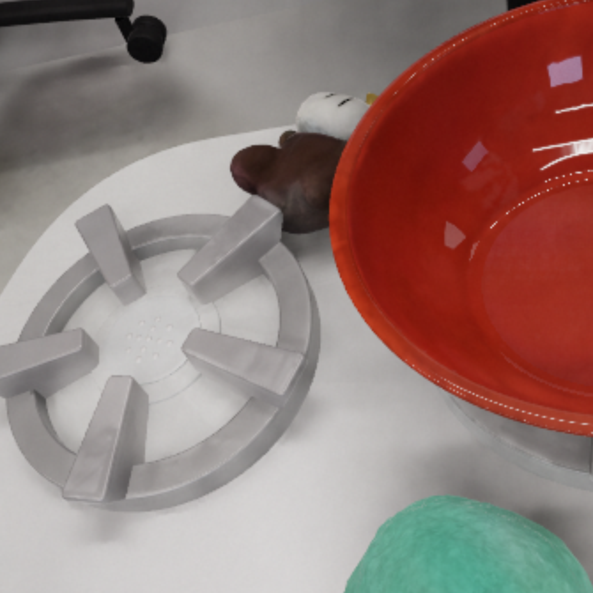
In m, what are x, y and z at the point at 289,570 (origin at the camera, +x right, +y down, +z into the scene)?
(-0.003, 0.089, 0.270)

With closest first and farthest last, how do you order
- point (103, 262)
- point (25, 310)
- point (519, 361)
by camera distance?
point (519, 361)
point (103, 262)
point (25, 310)

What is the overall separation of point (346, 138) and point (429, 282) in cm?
8.6

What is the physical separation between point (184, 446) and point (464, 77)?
16.4cm

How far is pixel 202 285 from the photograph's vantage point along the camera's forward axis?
0.322 metres

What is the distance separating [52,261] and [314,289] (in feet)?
0.441

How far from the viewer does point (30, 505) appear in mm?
311

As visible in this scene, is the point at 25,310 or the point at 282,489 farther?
the point at 25,310

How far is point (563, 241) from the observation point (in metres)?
0.280

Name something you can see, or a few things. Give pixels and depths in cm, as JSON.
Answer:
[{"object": "red bowl", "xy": [546, 169], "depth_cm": 29.3}]

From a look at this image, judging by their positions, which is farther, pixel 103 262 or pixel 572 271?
pixel 103 262

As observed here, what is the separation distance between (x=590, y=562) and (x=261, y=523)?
0.343 ft

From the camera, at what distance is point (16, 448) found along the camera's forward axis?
32.9 centimetres

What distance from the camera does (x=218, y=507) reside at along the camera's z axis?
0.290 meters

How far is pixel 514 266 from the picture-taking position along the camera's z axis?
0.280 metres

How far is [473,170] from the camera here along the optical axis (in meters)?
0.290

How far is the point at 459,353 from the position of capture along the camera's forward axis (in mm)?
251

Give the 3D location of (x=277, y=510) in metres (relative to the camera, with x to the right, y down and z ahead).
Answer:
(-0.007, 0.073, 0.283)
